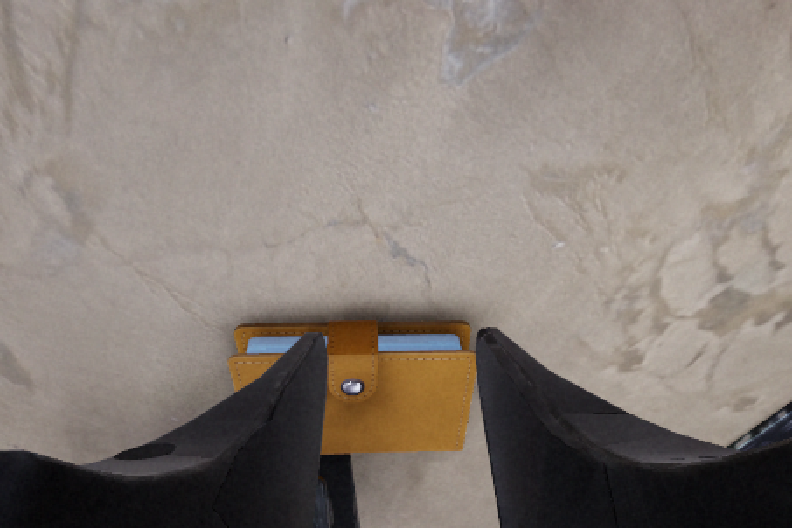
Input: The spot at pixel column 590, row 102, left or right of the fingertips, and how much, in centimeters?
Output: right by 6.4 cm
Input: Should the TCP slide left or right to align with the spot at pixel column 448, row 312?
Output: right
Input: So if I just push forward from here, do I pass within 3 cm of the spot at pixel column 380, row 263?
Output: nope
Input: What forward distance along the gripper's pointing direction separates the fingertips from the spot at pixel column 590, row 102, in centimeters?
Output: approx. 8.3 cm
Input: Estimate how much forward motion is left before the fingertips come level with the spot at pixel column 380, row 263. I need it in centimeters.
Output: approx. 6.5 cm
